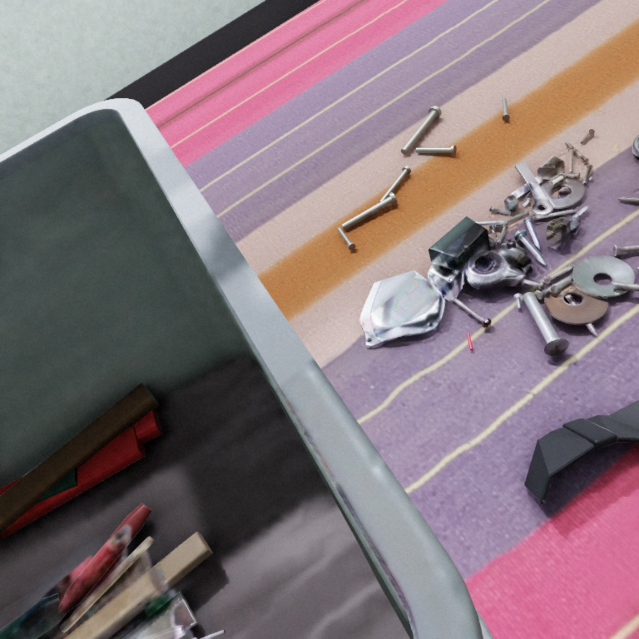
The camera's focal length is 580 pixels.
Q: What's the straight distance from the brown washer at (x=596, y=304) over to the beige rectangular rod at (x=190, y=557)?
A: 220 mm.
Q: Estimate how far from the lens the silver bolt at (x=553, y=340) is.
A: 269 mm.
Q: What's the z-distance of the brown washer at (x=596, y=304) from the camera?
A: 283 mm.
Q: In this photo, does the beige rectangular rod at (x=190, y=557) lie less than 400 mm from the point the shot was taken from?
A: Yes.
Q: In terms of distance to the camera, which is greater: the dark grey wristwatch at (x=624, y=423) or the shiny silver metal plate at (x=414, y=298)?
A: The shiny silver metal plate.
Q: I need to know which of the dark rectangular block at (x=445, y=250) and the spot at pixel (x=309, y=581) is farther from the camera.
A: The dark rectangular block at (x=445, y=250).
